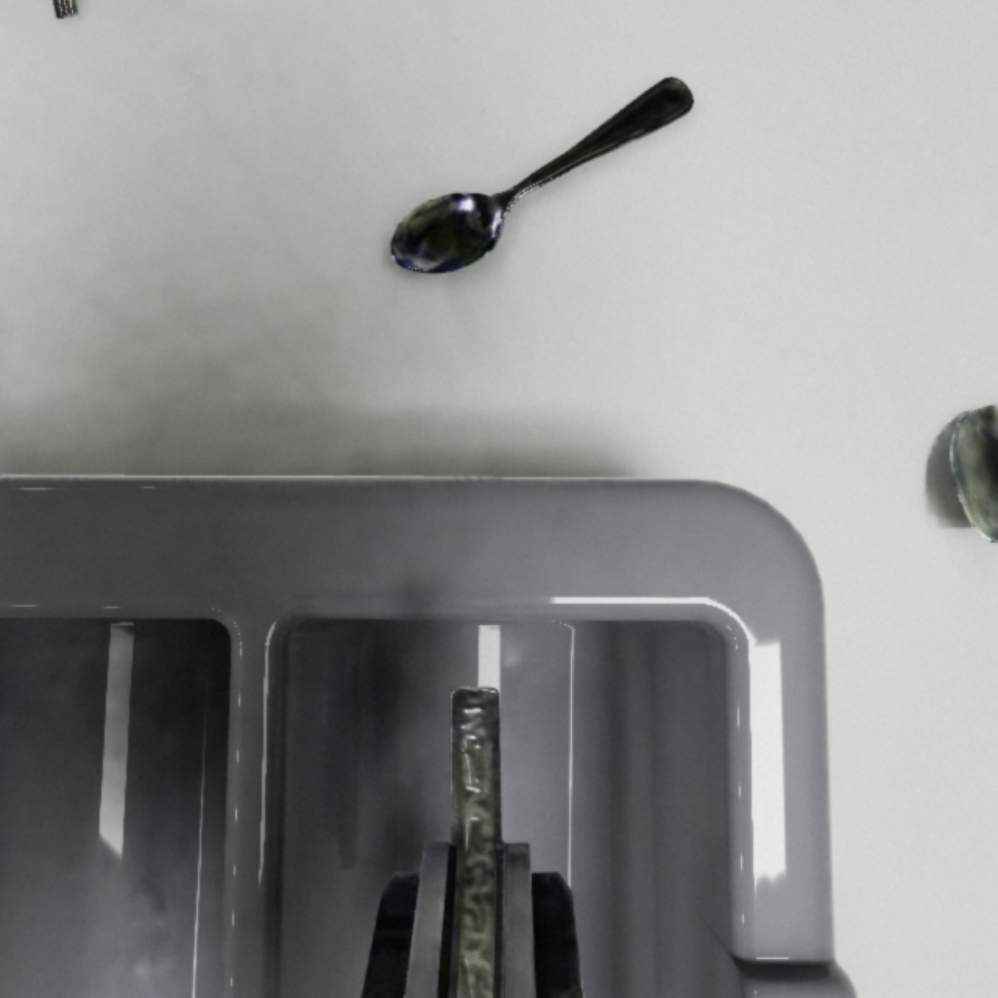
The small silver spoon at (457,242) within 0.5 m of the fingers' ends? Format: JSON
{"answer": true}

